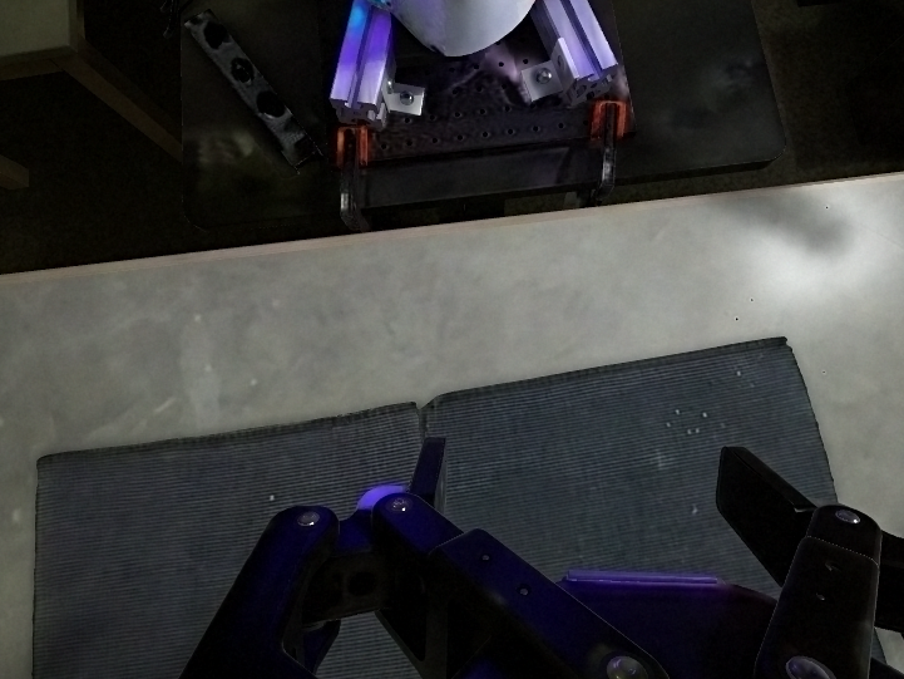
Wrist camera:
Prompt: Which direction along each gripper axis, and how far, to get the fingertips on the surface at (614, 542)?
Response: 0.07 m to the right, 0.18 m down, 0.21 m forward

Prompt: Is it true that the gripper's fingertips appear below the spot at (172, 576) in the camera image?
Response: no

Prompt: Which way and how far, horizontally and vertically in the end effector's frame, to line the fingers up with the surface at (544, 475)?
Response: 0.02 m to the right, 0.13 m down

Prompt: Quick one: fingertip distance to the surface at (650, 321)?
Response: ~0.30 m

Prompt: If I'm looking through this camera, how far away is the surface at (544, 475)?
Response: ~0.41 m

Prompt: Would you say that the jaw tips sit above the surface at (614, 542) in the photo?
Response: yes

